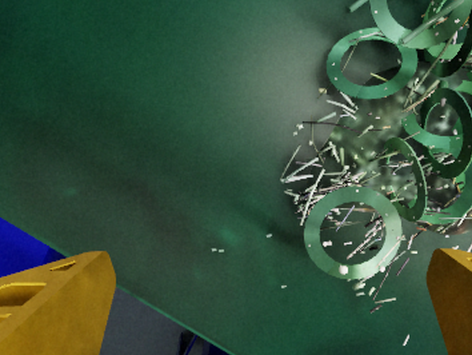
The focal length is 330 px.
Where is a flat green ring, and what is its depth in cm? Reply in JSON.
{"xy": [312, 239], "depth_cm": 23.1}
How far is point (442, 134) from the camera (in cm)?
27.2
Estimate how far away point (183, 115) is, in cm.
29.0
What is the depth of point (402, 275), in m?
0.311
